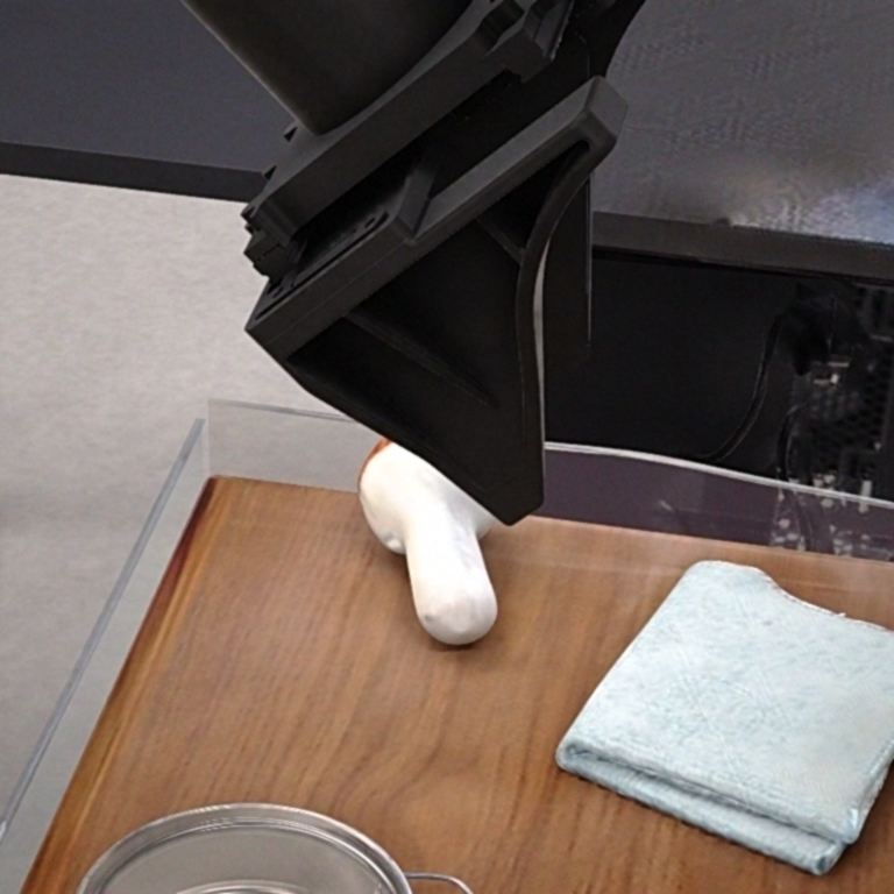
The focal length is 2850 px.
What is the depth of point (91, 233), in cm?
254.0
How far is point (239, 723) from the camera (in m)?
0.94
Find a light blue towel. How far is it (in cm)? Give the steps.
Location: (792, 687)
Edge pixels: (623, 653), (889, 768)
Apparent size = √((889 - 623)² + (768 - 653)²) = 290 px
Physical size ≈ 9.8 cm
Distance from the camera = focal length · physical size / apparent size = 2850 · 9.8 / 290 = 96.3 cm
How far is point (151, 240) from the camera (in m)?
2.53
